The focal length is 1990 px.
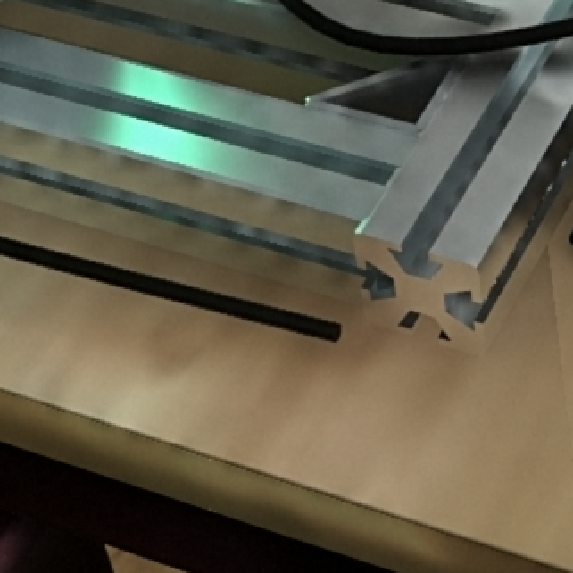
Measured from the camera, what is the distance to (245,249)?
0.614m

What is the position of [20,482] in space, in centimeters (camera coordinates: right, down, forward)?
(-9.0, 6.7, 68.1)

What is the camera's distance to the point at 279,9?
2.122 feet

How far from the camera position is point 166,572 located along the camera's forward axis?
1.549 meters

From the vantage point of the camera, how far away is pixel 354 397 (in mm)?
585

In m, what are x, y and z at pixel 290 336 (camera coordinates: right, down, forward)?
(0.001, 0.015, 0.604)

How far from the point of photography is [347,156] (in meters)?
0.598

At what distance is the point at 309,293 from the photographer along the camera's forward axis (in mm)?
615

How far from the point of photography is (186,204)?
61.1 cm

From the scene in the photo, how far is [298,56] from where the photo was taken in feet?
2.196

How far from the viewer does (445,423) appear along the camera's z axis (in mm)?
574
